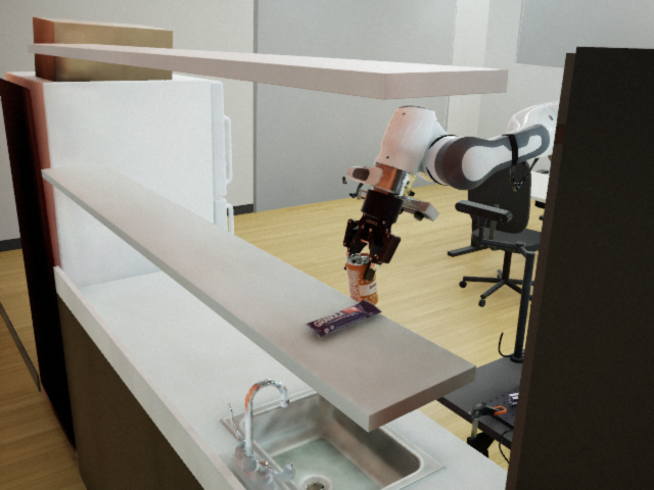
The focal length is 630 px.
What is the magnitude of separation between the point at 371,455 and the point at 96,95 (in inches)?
65.30

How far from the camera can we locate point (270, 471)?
4.569 feet

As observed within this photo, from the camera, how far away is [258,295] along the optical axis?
3.939 ft

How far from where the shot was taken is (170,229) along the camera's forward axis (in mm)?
1597

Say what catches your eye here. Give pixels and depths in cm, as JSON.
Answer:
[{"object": "faucet spout", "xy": [265, 383], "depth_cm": 140.3}, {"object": "purple snack bar", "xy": [343, 314], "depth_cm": 106.9}, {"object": "faucet handle", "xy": [284, 477], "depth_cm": 136.2}]

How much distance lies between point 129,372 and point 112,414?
34.2cm

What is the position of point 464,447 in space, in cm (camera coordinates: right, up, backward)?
(34.5, -50.9, -158.6)

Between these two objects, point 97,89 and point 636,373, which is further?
point 97,89

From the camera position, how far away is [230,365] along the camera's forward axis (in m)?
1.951

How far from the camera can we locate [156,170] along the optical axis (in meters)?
2.607

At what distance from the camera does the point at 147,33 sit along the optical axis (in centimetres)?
245.5

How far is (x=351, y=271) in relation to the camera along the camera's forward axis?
1.245 m

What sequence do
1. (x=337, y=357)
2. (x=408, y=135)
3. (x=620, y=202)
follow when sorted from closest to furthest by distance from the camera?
(x=620, y=202) < (x=337, y=357) < (x=408, y=135)

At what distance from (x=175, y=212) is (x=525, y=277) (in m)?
1.027

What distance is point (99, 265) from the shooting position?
8.450 feet

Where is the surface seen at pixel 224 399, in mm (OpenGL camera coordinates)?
(-288, -434, -1772)

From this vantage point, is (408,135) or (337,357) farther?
(408,135)

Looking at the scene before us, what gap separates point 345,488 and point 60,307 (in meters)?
1.432
